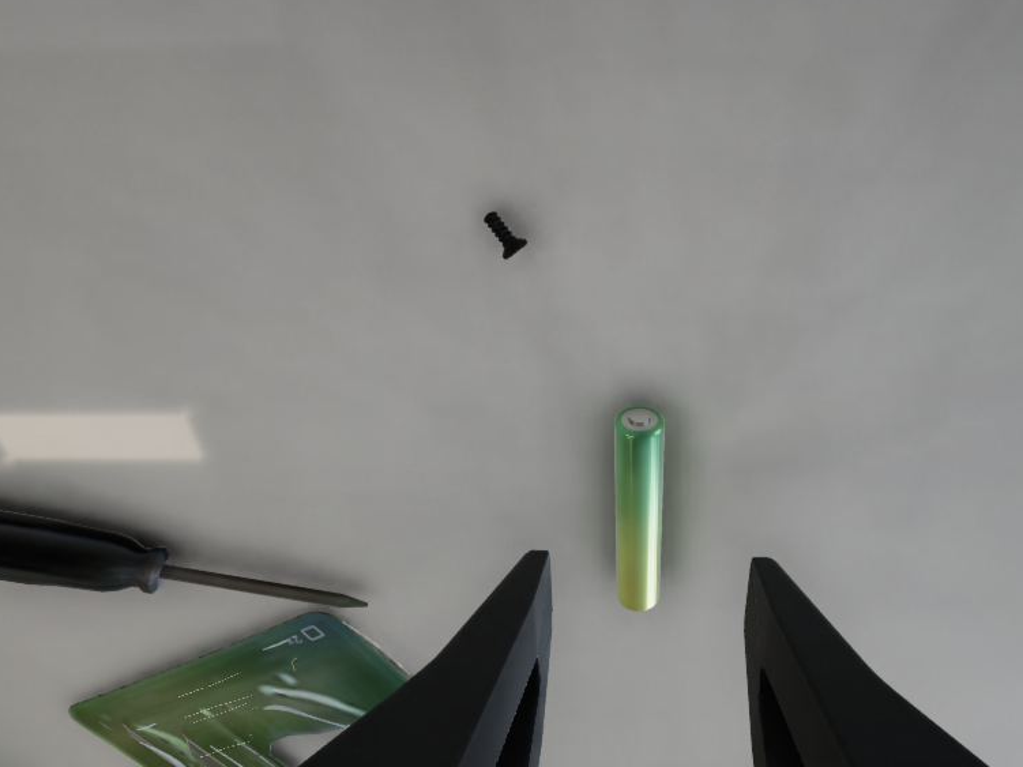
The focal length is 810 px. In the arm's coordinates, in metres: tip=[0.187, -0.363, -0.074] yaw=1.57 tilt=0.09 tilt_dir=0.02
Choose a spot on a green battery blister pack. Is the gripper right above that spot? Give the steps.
Green battery blister pack: at (214, 660)
Spot straight below the gripper: (648, 510)
Gap right in the picture ≈ -0.089 m
Gap up in the picture ≈ -0.052 m
Picture right, in the arm's axes = (cos(yaw), sin(yaw)) = (cos(1.57), sin(1.57)) = (0.001, 1.000)
Picture up, in the arm's axes = (-sin(yaw), cos(yaw)) = (-1.000, 0.001)
Move = gap right · picture right + gap up · picture up = -0.089 · (0.001, 1.000) + (-0.052) · (-1.000, 0.001) = (0.052, -0.089) m
New position = tip + move = (0.187, -0.363) + (0.052, -0.089) = (0.239, -0.452) m
Length of the move = √(0.052² + (-0.089)²) = 0.103 m
Lined up (within 0.02 m)? 0.103 ≥ 0.02, so no
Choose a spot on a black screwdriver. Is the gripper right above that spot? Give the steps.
Black screwdriver: at (89, 567)
Spot straight below the gripper: (648, 510)
Gap right in the picture ≈ -0.099 m
Gap up in the picture ≈ -0.017 m
Picture right, in the arm's axes = (cos(yaw), sin(yaw)) = (cos(1.57), sin(1.57)) = (0.001, 1.000)
Picture up, in the arm's axes = (-sin(yaw), cos(yaw)) = (-1.000, 0.001)
Move = gap right · picture right + gap up · picture up = -0.099 · (0.001, 1.000) + (-0.017) · (-1.000, 0.001) = (0.017, -0.099) m
New position = tip + move = (0.187, -0.363) + (0.017, -0.099) = (0.204, -0.462) m
Length of the move = √(0.017² + (-0.099)²) = 0.100 m
Lined up (within 0.02 m)? 0.100 ≥ 0.02, so no
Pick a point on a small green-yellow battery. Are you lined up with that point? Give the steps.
Small green-yellow battery: at (631, 572)
Spot straight below the gripper: (648, 510)
Gap right in the picture ≈ -0.002 m
Gap up in the picture ≈ -0.015 m
Picture right, in the arm's axes = (cos(yaw), sin(yaw)) = (cos(1.57), sin(1.57)) = (0.001, 1.000)
Picture up, in the arm's axes = (-sin(yaw), cos(yaw)) = (-1.000, 0.001)
Move = gap right · picture right + gap up · picture up = -0.002 · (0.001, 1.000) + (-0.015) · (-1.000, 0.001) = (0.015, -0.002) m
New position = tip + move = (0.187, -0.363) + (0.015, -0.002) = (0.202, -0.365) m
Length of the move = √(0.015² + (-0.002)²) = 0.015 m
Lined up (within 0.02 m)? 0.015 < 0.02, so yes
